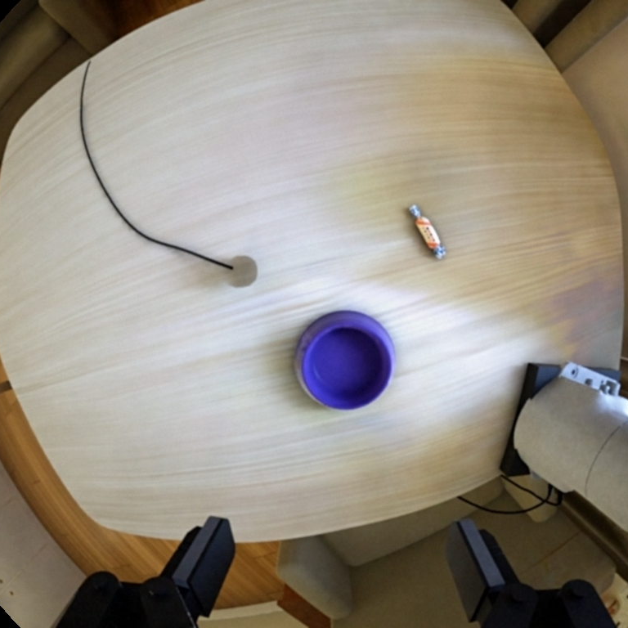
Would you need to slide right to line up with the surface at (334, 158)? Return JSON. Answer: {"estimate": false}
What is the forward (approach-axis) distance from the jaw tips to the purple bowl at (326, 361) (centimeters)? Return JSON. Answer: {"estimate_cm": 26.4}
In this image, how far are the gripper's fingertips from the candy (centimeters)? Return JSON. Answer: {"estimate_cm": 32.2}
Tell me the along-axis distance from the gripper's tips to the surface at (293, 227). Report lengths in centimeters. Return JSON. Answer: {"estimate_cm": 26.3}
